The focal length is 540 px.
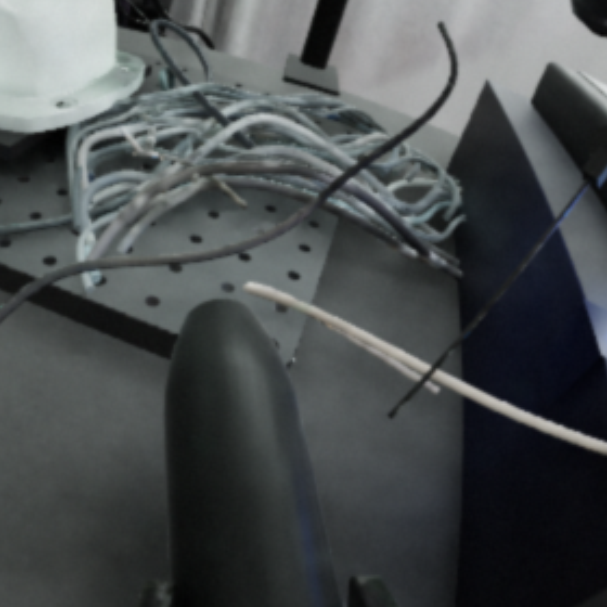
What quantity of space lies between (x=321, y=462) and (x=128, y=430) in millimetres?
75

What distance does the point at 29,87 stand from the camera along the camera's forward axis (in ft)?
0.82

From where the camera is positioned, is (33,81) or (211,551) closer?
(211,551)

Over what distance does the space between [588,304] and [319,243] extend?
0.15m

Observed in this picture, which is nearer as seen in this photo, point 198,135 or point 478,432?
point 478,432

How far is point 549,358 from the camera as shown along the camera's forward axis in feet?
0.60

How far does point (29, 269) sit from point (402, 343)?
0.18 m

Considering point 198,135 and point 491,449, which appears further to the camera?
point 198,135

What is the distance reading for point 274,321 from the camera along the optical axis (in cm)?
23.2

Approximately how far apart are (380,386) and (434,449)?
3.8 centimetres

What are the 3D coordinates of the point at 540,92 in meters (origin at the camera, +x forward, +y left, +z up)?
(0.362, -0.181, 0.157)

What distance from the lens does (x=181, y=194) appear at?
0.849ft

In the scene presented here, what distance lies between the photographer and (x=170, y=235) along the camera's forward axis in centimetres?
25.5

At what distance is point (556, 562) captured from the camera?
0.430 feet

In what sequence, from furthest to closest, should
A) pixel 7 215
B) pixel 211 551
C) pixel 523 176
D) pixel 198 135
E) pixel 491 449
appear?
pixel 198 135, pixel 523 176, pixel 7 215, pixel 491 449, pixel 211 551

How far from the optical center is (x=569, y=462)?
148 mm

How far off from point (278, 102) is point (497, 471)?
0.25m

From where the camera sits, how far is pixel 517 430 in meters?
0.19

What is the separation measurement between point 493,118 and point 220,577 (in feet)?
1.16

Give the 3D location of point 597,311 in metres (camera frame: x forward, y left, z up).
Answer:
(0.169, -0.101, -0.002)

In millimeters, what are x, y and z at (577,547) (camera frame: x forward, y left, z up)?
(125, -77, -64)

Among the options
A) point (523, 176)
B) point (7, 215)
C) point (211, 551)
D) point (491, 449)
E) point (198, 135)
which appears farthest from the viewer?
point (198, 135)

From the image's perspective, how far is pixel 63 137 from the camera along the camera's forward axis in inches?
11.74
